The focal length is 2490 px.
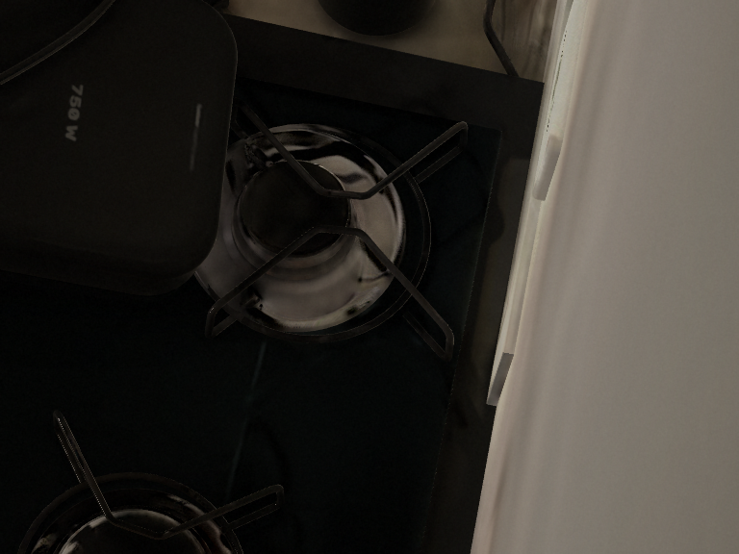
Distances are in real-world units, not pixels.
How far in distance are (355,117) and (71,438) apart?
0.307 m

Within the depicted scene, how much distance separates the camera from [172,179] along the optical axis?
1560 millimetres

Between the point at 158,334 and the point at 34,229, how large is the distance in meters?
0.132

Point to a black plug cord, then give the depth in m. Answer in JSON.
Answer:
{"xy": [488, 32], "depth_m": 1.735}

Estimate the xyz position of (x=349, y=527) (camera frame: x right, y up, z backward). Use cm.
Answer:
(-1.2, -15.8, -157.0)

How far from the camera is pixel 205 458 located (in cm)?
158.1

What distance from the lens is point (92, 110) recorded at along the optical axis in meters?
1.559

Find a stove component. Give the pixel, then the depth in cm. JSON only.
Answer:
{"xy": [449, 349], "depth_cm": 159.4}

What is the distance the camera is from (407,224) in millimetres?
1652

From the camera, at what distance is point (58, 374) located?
1596mm

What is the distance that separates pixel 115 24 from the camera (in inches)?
62.28

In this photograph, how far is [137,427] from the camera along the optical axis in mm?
1586

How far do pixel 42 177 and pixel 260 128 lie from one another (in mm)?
162

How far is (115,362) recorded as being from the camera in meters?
1.602

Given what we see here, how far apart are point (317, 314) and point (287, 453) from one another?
0.097 meters

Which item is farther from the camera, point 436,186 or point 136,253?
point 436,186

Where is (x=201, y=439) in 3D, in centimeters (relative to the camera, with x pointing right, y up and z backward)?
(-10.7, -10.3, -158.6)

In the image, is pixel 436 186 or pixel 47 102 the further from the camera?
pixel 436 186
